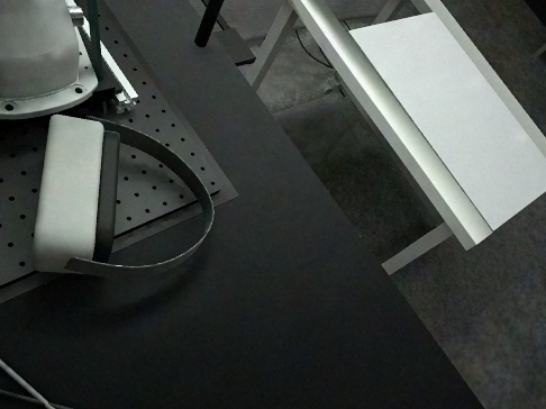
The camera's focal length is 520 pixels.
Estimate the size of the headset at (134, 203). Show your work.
Real size ≈ 20.5 cm
Edge pixels: (40, 190), (213, 214)
Size in pixels = √((213 - 40)² + (214 - 190)²) = 175 px
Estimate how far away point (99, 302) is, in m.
0.590
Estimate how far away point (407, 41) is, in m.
1.720
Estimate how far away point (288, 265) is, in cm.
72.6
